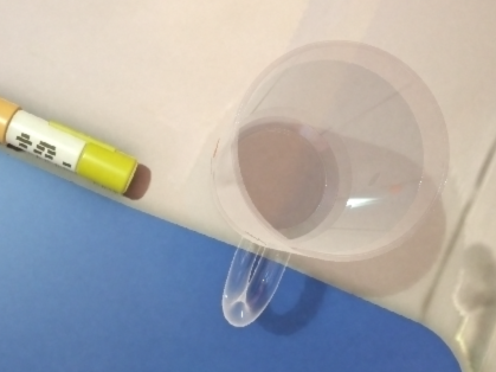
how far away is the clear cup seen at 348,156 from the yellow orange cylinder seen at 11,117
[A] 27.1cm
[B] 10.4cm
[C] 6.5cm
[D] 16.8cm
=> D
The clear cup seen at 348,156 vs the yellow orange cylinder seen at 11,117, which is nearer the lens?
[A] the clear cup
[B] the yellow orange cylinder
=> A
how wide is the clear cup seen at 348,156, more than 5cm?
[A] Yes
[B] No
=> A
